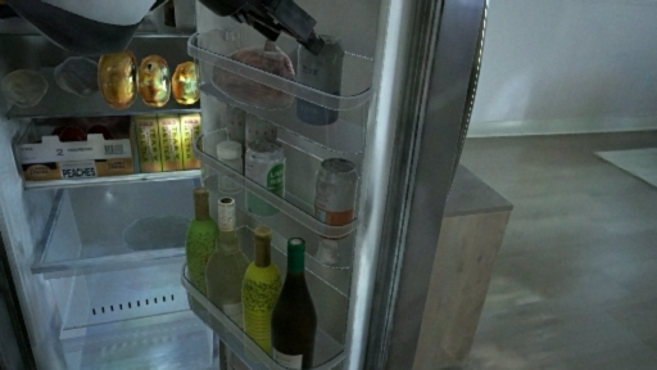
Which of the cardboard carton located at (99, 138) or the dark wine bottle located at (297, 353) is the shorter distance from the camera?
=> the dark wine bottle
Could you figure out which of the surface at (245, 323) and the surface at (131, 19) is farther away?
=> the surface at (245, 323)
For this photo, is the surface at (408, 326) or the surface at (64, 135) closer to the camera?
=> the surface at (408, 326)
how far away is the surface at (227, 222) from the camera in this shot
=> 84.8cm
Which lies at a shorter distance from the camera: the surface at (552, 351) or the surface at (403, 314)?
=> the surface at (403, 314)
